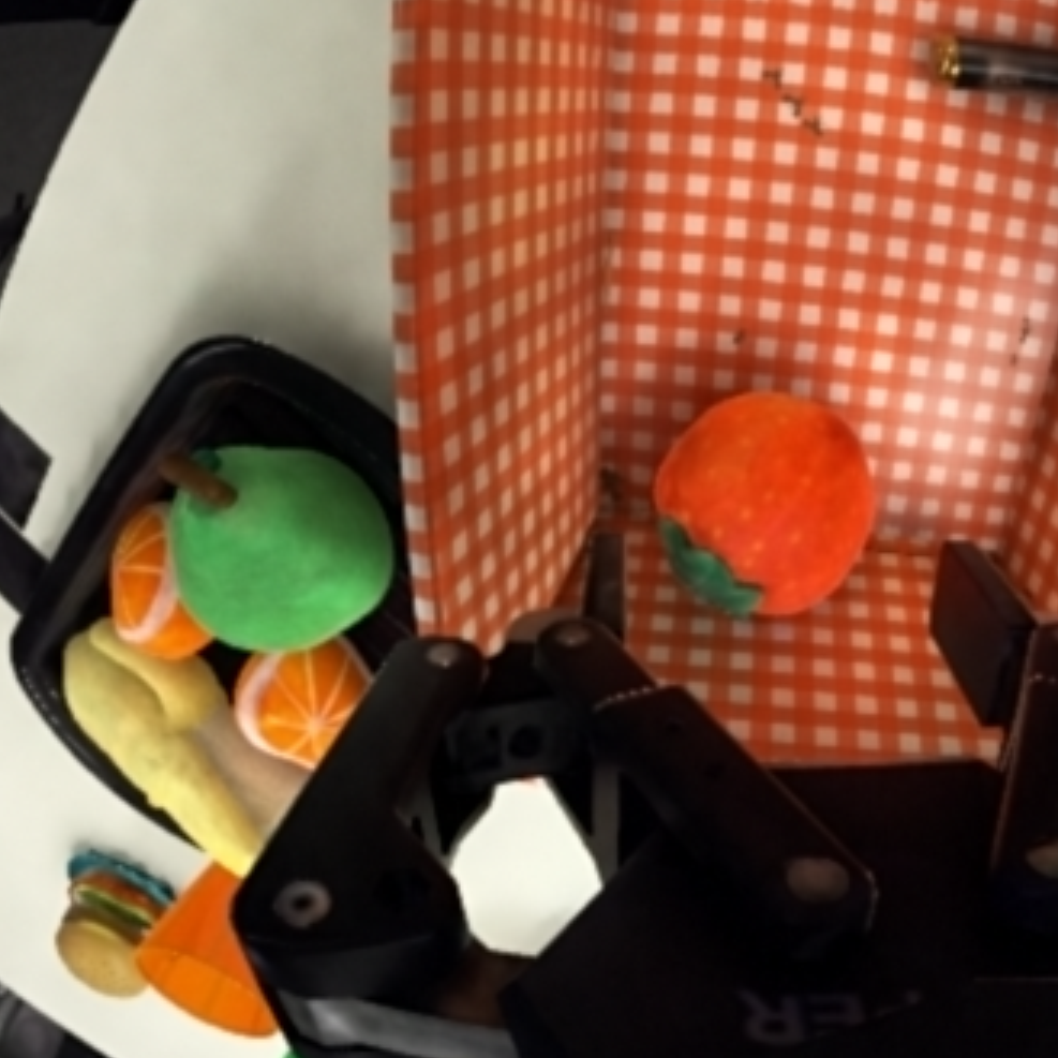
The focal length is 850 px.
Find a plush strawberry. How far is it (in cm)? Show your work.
Location: (805, 493)
Endpoints: (748, 392), (782, 613)
Size in pixels = sqrt((782 - 748)**2 + (613 - 392)**2) = 224 px
Real size ~ 5.5 cm
Distance = focal length * real size / size in pixels = 850 * 5.5 / 224 = 20.9 cm
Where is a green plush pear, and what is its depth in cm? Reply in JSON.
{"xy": [287, 519], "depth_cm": 19.6}
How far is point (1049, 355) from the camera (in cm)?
21.7
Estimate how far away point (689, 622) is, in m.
0.223
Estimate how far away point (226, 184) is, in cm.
22.3
